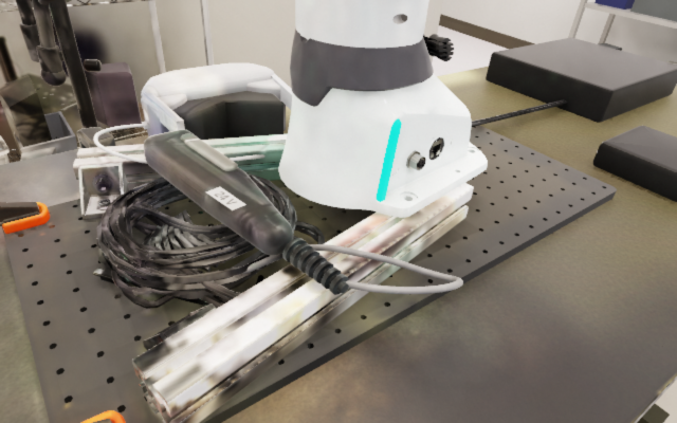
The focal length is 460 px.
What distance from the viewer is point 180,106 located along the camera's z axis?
1.807 feet

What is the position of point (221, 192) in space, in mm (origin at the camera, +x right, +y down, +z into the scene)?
(-94, -15, 370)

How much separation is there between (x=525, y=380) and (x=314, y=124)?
0.856ft

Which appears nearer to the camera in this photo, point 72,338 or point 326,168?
point 72,338

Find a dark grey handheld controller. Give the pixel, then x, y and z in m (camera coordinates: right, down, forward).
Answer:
[183,154], at (-0.141, -0.051, 0.418)

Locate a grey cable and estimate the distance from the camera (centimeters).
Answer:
(394, 290), 31.4 centimeters

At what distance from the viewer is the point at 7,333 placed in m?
0.346

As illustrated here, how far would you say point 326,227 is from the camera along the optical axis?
1.515ft

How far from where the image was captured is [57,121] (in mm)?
1735

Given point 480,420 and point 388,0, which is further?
point 388,0

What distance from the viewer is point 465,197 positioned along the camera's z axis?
0.459 metres

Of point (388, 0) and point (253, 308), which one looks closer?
point (253, 308)

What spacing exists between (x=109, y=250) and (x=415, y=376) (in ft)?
0.840

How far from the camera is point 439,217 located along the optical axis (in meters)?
0.429

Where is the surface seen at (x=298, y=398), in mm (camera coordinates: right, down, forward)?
(-27, 128, 316)

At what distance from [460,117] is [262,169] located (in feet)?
0.721

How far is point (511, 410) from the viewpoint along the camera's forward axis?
0.318 m

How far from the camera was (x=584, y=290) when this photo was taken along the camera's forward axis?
1.390 feet
